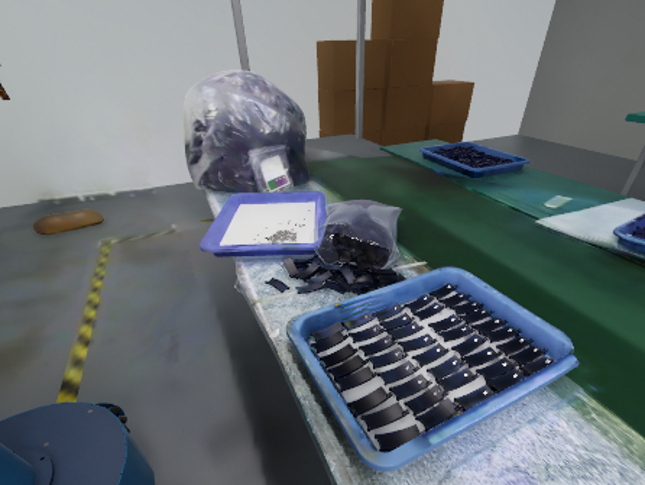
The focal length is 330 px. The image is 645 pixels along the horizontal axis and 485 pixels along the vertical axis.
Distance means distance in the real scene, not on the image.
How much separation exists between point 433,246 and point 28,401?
5.347 feet

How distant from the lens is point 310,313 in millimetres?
517

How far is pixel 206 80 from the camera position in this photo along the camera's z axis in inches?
40.18

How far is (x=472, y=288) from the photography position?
57.8 cm

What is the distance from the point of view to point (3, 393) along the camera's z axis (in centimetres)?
132.3

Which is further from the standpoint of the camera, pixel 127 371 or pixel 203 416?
pixel 127 371

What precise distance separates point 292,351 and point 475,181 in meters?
0.958

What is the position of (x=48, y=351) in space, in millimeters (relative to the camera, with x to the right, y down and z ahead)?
(-1259, 524, 1531)

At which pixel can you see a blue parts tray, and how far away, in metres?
(518, 320), 0.498 metres

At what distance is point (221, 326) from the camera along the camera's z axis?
5.343ft

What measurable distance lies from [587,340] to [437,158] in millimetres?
982

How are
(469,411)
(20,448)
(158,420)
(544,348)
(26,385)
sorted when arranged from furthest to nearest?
(26,385)
(158,420)
(20,448)
(544,348)
(469,411)

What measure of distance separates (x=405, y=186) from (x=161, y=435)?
123.1 cm

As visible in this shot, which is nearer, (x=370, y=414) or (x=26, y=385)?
(x=370, y=414)

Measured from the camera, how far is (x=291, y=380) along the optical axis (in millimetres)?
448

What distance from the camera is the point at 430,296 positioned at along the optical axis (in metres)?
0.598

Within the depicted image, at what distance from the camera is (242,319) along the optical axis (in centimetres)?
167.1

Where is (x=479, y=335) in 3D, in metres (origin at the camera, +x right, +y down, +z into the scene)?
(0.252, 0.153, 0.500)
